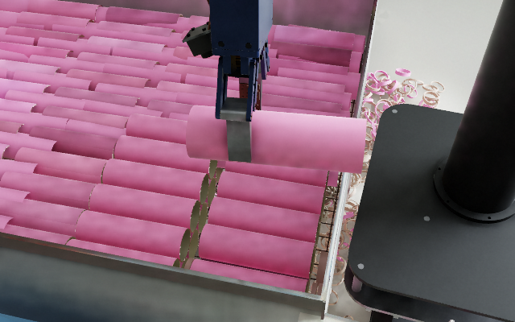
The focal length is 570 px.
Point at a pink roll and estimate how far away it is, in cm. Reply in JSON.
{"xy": [301, 143], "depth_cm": 53.1}
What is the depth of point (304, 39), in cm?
121.6
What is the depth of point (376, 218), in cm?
122.9
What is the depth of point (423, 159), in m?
1.33
